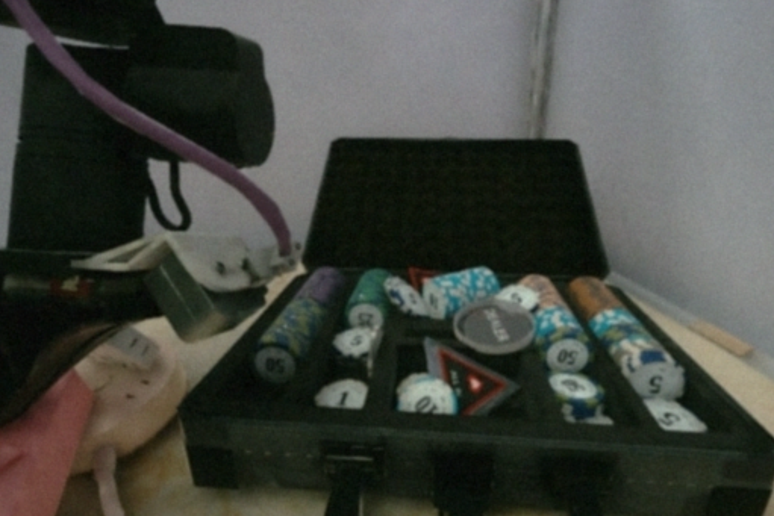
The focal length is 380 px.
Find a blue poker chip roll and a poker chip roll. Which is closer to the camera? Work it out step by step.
Blue poker chip roll: pixel (441, 289), depth: about 32.1 cm
Poker chip roll: pixel (290, 327), depth: about 27.9 cm
Comparison: 27.9 < 32.1
Answer: poker chip roll
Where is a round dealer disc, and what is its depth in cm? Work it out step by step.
Position in the image: (491, 332)
Endpoints: (454, 326), (534, 326)
Size in the image = 534 - 454 = 80 px
Actual size: about 6.1 cm
Distance = focal length * actual size / size in the image = 380 * 6.1 / 80 = 29.0 cm
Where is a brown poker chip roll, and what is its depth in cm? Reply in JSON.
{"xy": [594, 297], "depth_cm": 33.2}
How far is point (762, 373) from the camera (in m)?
0.340
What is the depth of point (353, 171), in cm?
50.1
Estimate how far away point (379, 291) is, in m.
0.341
